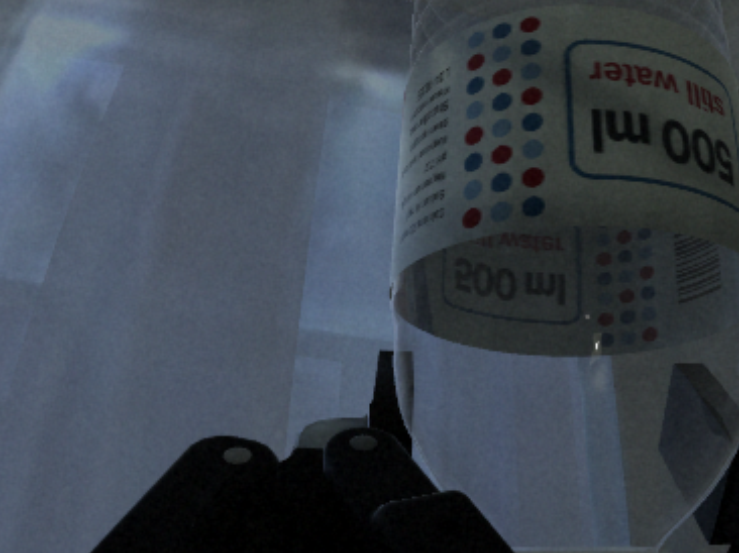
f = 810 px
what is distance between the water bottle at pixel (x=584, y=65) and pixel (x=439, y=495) 0.065 m
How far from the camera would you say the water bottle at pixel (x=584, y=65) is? 0.114 m
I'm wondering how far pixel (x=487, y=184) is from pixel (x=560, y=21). 0.030 m
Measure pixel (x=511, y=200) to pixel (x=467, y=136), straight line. 0.015 m
